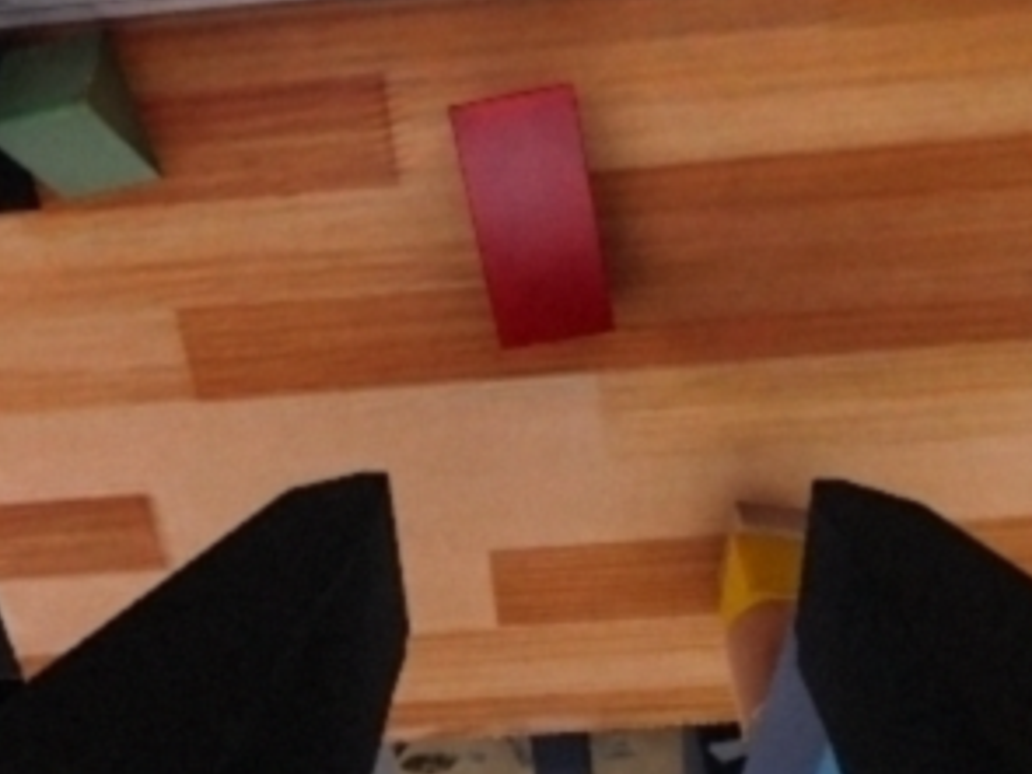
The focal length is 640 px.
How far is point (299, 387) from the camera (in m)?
0.20
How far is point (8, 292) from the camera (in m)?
0.19
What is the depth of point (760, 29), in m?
0.17
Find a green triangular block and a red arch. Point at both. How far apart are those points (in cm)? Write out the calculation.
Green triangular block: pixel (64, 89), depth: about 16.0 cm
Red arch: pixel (568, 295), depth: about 15.9 cm
Offset across the image: about 13.6 cm
Depth offset = 16.0 - 15.9 = 0.1 cm
Total distance = sqrt(offset across the image^2 + depth offset^2) = sqrt(13.6^2 + 0.1^2) = 13.6 cm
